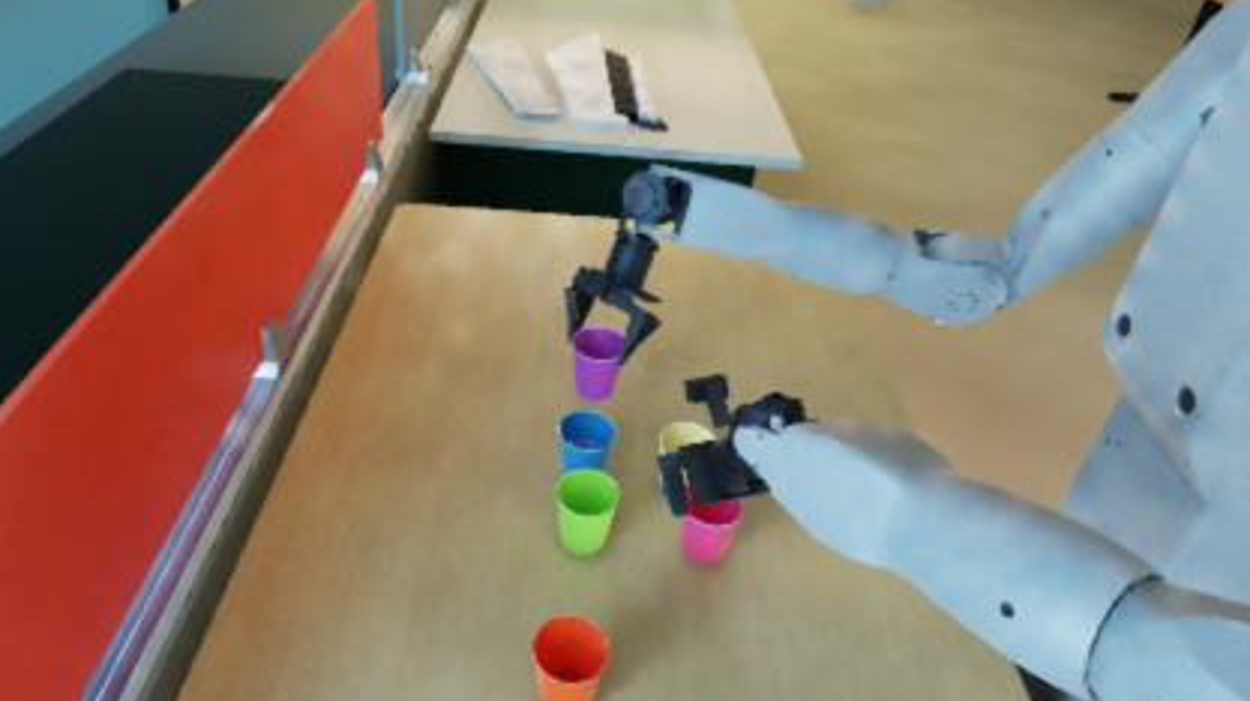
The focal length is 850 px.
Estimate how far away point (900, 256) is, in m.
1.10
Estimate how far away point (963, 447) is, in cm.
234.6
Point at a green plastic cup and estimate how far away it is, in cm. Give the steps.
Location: (580, 525)
Endpoints: (589, 470), (589, 553)
Apparent size = 553 - 470 = 83 px
Physical size ≈ 9.9 cm
Distance = focal length * physical size / apparent size = 850 * 9.9 / 83 = 101.4 cm
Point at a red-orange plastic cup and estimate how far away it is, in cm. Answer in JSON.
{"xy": [562, 642], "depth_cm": 89.7}
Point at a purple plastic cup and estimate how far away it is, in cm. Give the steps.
Location: (598, 349)
Endpoints: (598, 326), (598, 401)
Apparent size = 401 - 326 = 75 px
Physical size ≈ 10.4 cm
Distance = focal length * physical size / apparent size = 850 * 10.4 / 75 = 117.9 cm
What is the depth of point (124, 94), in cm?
200.5
